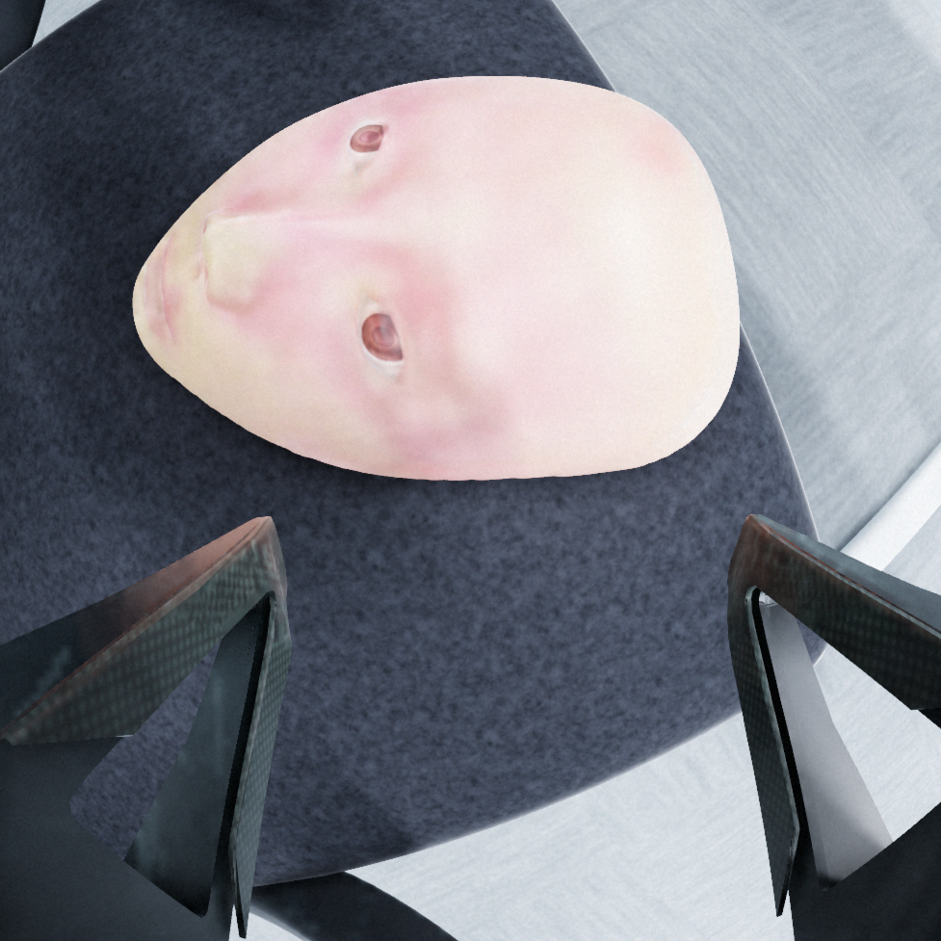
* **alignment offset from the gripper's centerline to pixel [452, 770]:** 0.5 inches to the left, 5.7 inches down
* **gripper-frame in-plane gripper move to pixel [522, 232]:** 0.3 inches to the right, 1.4 inches up
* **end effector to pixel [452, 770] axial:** 1.5 inches
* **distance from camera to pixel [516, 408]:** 5.9 inches
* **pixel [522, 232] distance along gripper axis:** 3.1 inches
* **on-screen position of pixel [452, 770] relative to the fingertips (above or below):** below
